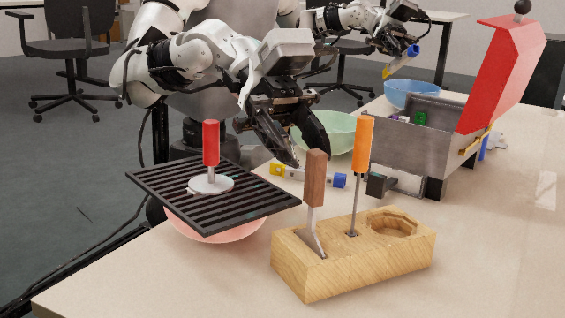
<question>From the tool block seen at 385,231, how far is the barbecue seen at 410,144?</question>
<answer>0.181 metres</answer>
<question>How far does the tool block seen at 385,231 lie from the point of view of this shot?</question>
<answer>0.566 metres</answer>
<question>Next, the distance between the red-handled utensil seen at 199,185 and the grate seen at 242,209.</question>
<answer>0.071 metres</answer>
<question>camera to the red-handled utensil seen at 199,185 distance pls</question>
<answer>0.558 metres</answer>
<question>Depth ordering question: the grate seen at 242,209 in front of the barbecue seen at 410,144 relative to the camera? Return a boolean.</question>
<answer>true</answer>
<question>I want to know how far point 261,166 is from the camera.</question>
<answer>0.787 metres</answer>
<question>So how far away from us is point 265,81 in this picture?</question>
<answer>0.504 metres</answer>
